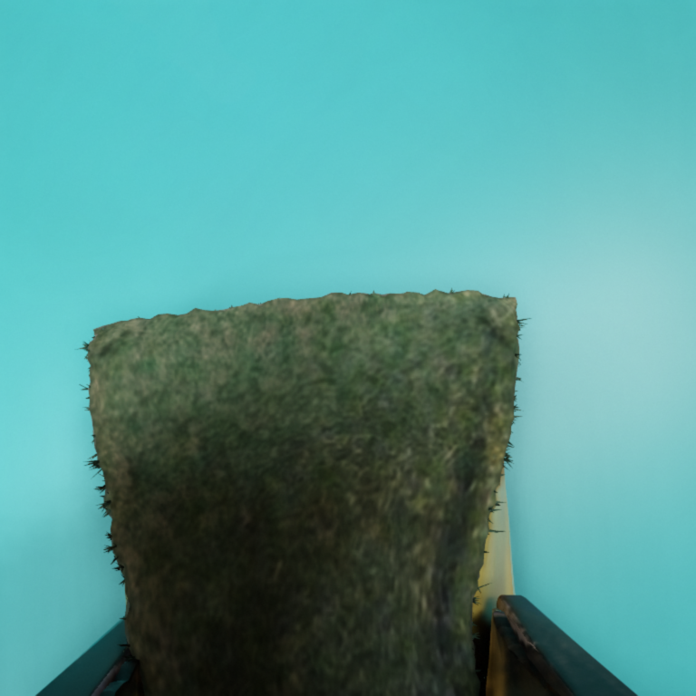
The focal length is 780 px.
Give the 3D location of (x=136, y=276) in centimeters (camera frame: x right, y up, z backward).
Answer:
(-3.3, 1.1, -12.3)

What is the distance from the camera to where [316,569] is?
8.5 centimetres

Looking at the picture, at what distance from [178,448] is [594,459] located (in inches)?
2.56

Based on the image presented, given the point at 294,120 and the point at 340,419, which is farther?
the point at 294,120

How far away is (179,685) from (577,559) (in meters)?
0.063

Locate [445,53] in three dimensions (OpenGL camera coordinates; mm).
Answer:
(16, 50, -131)

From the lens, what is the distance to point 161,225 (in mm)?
125

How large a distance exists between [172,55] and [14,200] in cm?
3.5

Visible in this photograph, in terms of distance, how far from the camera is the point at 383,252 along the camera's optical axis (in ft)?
0.408

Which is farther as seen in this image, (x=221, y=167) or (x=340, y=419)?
(x=221, y=167)

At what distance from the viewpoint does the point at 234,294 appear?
0.123 meters

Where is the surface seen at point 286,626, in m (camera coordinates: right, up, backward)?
(-0.007, -0.030, -0.083)

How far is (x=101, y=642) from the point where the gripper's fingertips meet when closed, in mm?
29

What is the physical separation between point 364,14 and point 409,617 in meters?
0.098

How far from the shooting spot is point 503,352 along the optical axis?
91mm

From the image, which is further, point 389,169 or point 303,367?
point 389,169

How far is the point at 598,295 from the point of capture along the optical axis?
123 mm

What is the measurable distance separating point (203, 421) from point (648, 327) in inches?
2.90

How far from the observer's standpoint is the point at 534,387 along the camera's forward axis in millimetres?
120

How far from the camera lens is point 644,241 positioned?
12.5 cm

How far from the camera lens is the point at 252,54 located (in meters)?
0.131

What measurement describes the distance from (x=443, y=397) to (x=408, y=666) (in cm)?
3.0

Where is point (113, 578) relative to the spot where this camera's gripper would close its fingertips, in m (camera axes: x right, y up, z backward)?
(-0.032, 0.003, -0.016)

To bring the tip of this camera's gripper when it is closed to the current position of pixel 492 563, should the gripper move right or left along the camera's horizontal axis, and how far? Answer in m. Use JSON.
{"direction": "right", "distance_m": 0.020}
